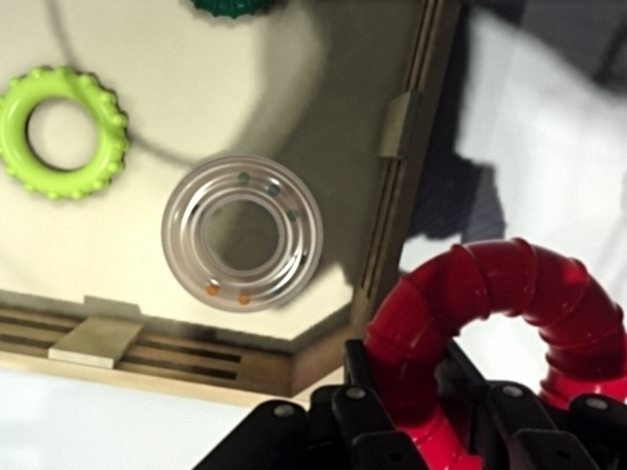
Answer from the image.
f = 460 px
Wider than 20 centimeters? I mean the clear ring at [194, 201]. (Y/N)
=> N
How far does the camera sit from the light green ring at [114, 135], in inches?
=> 9.1 inches
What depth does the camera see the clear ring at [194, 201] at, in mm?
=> 229 millimeters
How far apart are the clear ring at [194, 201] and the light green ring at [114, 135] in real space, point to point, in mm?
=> 54 millimeters
